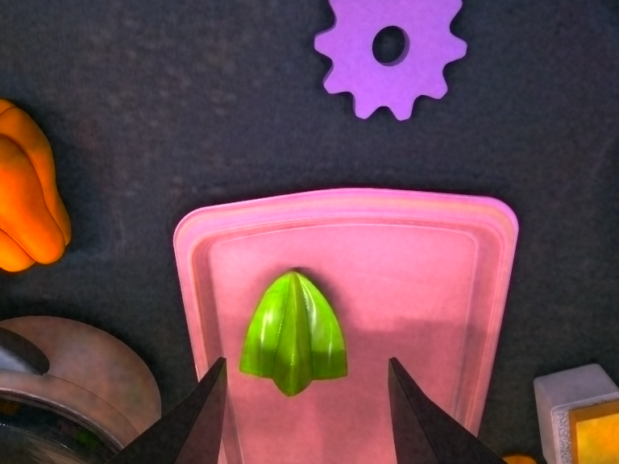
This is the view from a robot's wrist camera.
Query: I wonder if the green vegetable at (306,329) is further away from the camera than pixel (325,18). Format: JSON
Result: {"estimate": true}
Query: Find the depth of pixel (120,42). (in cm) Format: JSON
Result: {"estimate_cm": 16.6}
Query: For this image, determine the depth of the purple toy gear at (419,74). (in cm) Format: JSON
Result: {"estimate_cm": 16.4}
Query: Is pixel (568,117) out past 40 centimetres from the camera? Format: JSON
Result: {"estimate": false}
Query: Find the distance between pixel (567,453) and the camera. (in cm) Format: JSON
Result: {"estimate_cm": 24.4}
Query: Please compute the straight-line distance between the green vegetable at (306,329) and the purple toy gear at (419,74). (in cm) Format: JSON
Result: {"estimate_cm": 11.1}
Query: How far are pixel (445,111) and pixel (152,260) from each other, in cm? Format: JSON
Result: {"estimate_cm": 14.5}
